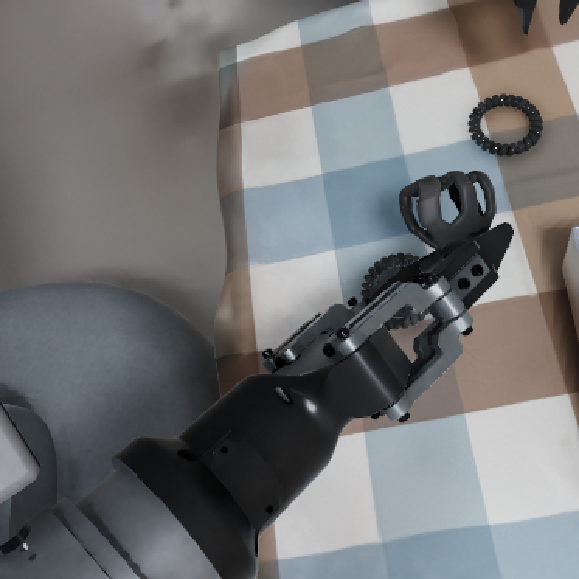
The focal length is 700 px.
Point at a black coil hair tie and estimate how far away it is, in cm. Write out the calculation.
Position in the image: (523, 106)
Opposite edges: (472, 138), (538, 111)
Size in pixels = sqrt((538 - 472)^2 + (138 - 111)^2) = 71 px
Actual size: about 5.2 cm
Depth = focal length * actual size / size in pixels = 700 * 5.2 / 71 = 51.3 cm
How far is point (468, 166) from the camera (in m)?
0.51
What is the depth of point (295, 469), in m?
0.26
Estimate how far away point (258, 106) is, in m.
0.57
